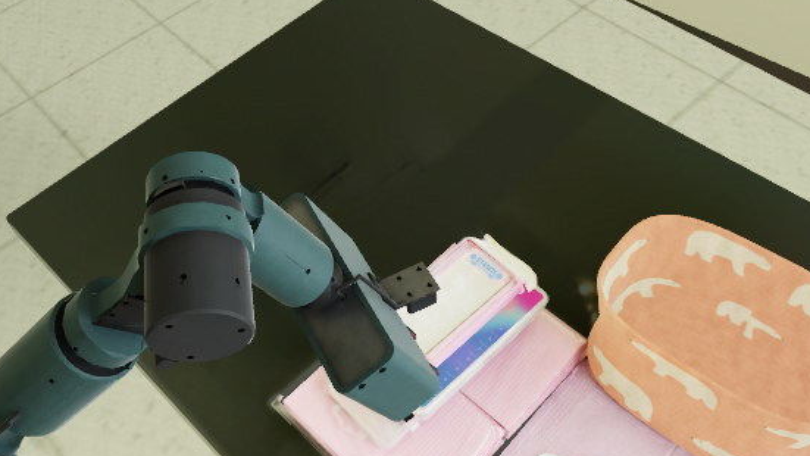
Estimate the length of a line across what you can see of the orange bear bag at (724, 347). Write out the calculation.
Physical size ≈ 17.7 cm
Edge pixels: (668, 438), (781, 257)
Size in the image = √((781 − 668)² + (438 − 257)²) = 213 px
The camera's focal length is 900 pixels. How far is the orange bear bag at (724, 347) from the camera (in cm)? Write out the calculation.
Depth = focal length × physical size / size in the image = 900 × 17.7 / 213 = 74.8 cm
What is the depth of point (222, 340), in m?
0.45
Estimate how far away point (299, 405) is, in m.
0.82
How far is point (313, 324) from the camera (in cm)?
58.0
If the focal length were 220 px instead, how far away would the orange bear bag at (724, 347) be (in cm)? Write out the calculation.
Depth = focal length × physical size / size in the image = 220 × 17.7 / 213 = 18.3 cm
